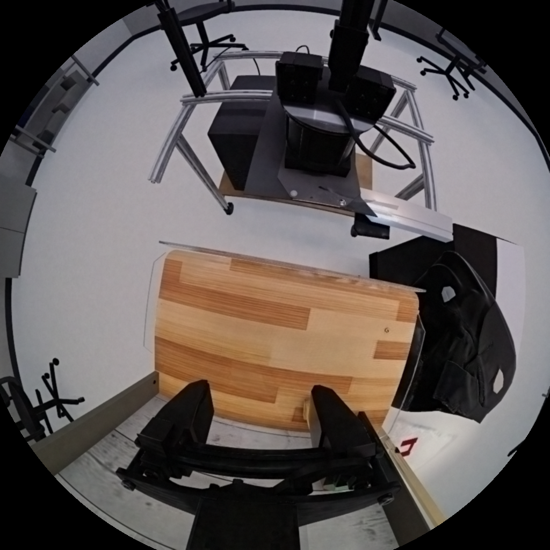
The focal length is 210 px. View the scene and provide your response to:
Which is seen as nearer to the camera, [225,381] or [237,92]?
[225,381]

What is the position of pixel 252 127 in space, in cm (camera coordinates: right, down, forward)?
(-4.8, -31.2, 35.5)

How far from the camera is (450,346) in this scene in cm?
27.7

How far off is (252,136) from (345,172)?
0.778ft

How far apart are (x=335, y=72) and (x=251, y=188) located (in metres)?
0.182

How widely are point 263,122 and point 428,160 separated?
33.4 centimetres

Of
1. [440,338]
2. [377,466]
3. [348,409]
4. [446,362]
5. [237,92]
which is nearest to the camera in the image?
[377,466]

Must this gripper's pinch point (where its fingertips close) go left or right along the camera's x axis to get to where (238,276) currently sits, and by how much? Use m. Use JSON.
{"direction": "left", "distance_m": 0.040}

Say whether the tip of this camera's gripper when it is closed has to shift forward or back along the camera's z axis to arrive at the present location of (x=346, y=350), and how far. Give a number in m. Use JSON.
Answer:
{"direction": "forward", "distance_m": 0.164}

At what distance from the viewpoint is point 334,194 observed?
0.253m

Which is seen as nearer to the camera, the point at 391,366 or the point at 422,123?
the point at 391,366

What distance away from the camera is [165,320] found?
27.2 centimetres

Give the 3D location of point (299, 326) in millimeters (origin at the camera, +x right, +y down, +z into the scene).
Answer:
(32, 68, 265)

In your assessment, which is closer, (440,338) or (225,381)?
(225,381)

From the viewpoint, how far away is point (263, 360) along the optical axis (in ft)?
0.867

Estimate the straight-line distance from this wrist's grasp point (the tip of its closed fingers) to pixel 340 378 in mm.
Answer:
207

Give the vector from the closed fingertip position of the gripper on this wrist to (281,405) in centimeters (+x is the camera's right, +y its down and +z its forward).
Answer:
(1.7, 12.3, 16.2)

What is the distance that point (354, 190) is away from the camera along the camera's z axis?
0.827 ft

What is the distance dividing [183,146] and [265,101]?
19.6 cm

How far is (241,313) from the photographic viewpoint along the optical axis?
26.9 cm

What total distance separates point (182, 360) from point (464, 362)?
513mm

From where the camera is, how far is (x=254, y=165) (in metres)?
0.263

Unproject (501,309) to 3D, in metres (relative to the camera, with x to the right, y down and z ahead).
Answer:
(0.587, 0.090, 0.294)

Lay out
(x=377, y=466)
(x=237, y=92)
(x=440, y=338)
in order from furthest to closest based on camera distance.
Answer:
(x=440, y=338) → (x=237, y=92) → (x=377, y=466)

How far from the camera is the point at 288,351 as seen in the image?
26.4 cm

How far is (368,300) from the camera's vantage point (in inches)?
10.39

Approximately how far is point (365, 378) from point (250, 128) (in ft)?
1.658
